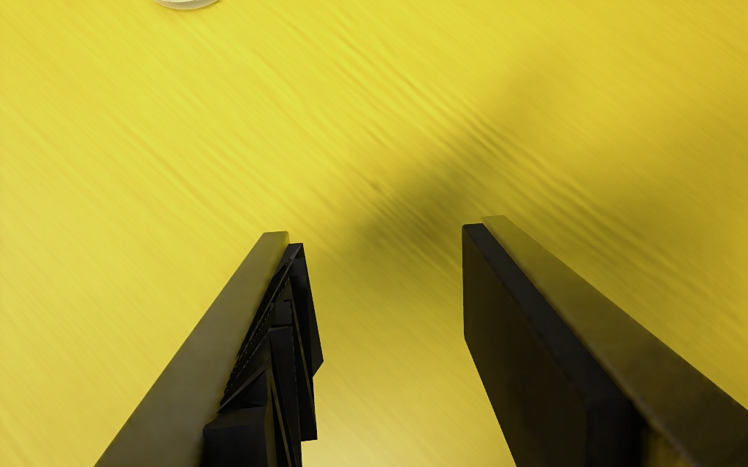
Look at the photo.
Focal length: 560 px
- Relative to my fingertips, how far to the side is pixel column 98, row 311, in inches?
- 4.7 inches to the left to line up with pixel column 98, row 311.
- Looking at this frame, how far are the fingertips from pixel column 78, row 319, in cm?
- Around 20.9 centimeters, I'd say.
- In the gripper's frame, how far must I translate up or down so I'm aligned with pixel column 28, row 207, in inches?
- The up/down offset of pixel column 28, row 207 from the tool axis, in the tool frame, is 1.2 inches down.
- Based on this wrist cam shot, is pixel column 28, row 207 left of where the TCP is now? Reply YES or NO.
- YES
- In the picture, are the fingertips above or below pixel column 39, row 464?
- In the picture, the fingertips are above pixel column 39, row 464.
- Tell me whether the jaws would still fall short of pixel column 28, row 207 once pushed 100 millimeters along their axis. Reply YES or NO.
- YES
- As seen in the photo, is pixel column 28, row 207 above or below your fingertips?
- Pixel column 28, row 207 appears above the fingertips in the photo.
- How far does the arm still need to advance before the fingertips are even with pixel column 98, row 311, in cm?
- Around 15.1 centimeters to go.
